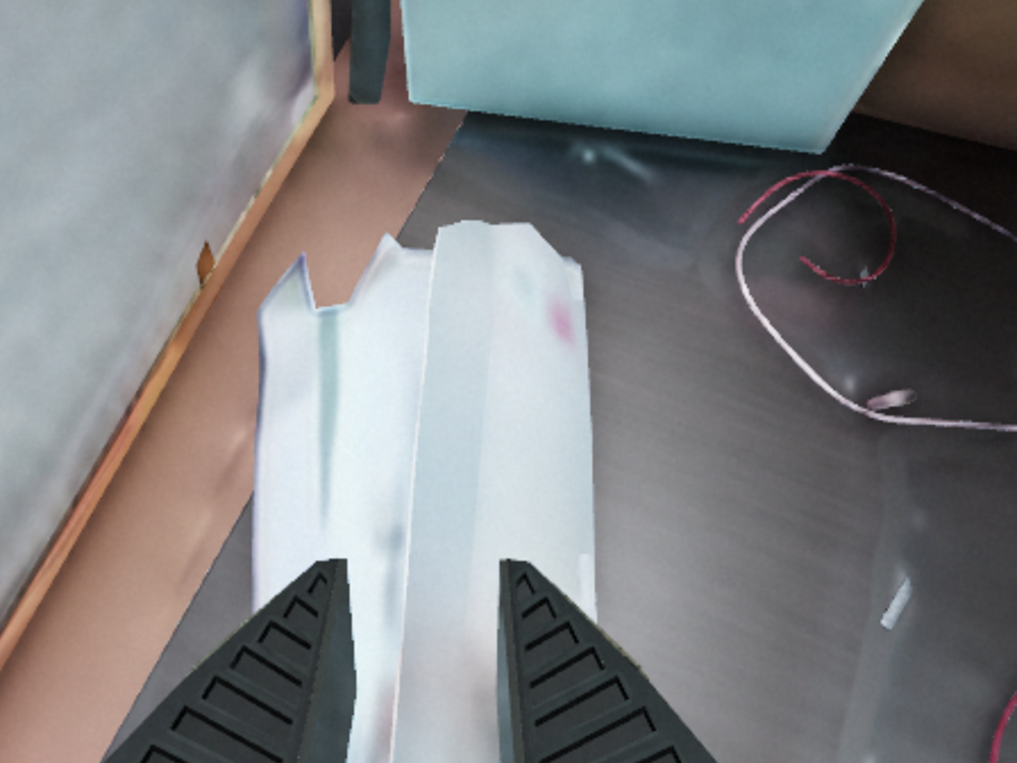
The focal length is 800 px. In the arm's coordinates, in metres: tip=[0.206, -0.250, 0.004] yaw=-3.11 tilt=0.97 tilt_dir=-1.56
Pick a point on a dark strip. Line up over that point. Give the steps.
Dark strip: pixel (362, 66)
Where the gripper would land: (426, 649)
Error right in the image: about -0.028 m
Error up in the image: about 0.195 m
Image right, in the arm's axes = (cos(yaw), sin(yaw)) = (cos(-3.11), sin(-3.11)) = (-1.000, -0.032)
Image up, in the arm's axes = (-sin(yaw), cos(yaw)) = (0.032, -1.000)
Move = error right * image right + error up * image up = -0.028 * (-1.000, -0.032) + 0.195 * (0.032, -1.000) = (0.034, -0.194) m
Goal = tip + move = (0.206, -0.250) + (0.034, -0.194) = (0.240, -0.444) m
Distance to move = sqrt(0.034^2 + (-0.194)^2) = 0.197 m
Lined up before moving (within 0.02 m)? 0.197 >= 0.02, so no
